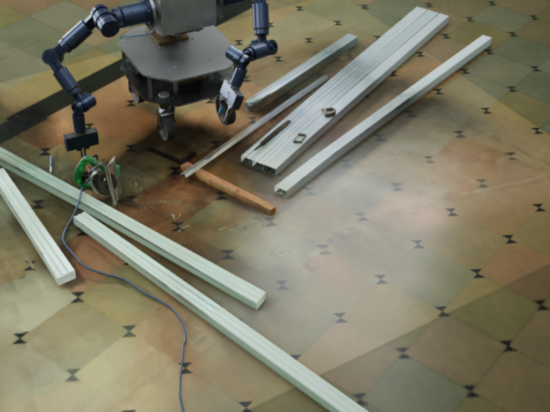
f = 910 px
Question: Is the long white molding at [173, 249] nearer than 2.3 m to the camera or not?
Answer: No

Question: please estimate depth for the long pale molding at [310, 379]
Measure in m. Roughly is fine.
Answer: 3.5 m

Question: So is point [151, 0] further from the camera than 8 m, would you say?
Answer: No

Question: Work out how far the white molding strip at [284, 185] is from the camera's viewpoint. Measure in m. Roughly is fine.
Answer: 4.4 m

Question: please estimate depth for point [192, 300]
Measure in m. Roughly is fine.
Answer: 3.8 m

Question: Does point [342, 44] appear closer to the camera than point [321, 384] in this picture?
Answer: No

